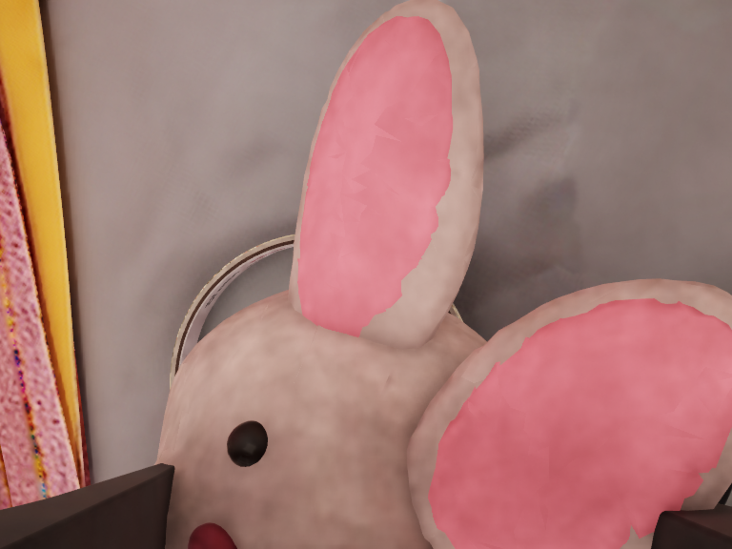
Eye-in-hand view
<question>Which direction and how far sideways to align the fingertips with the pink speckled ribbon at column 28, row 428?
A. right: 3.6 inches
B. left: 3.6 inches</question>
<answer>B.</answer>
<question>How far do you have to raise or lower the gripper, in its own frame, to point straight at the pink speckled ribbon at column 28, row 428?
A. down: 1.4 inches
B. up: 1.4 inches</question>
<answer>A.</answer>
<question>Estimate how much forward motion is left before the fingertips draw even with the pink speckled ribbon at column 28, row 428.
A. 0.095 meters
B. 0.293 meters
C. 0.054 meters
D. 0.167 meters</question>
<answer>A.</answer>
